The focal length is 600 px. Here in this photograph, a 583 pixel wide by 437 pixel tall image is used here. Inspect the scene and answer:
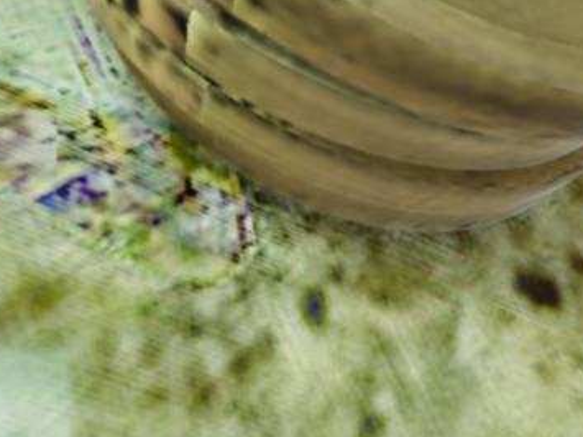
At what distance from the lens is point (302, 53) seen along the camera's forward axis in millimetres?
112

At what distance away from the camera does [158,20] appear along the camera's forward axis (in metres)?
0.125

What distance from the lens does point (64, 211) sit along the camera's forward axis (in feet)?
0.506

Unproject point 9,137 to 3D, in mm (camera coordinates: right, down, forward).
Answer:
(-64, -21, 160)

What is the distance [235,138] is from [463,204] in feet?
0.191

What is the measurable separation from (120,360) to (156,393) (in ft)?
0.034

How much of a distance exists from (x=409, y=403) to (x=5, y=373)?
0.086 metres

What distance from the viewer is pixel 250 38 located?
0.116 m

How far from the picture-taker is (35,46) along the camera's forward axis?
0.175 m

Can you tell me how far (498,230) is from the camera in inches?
7.37

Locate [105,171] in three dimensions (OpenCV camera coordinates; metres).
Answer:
(-0.043, -0.013, 0.162)

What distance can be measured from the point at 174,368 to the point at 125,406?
1.1cm

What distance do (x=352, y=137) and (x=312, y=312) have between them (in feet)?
0.166

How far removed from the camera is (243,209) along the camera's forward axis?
0.167 m

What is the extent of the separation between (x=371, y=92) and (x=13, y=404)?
0.294ft

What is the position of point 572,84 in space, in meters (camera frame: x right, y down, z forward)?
(0.054, -0.026, 0.105)

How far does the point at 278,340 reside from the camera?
15.1 cm

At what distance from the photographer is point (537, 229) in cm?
19.2
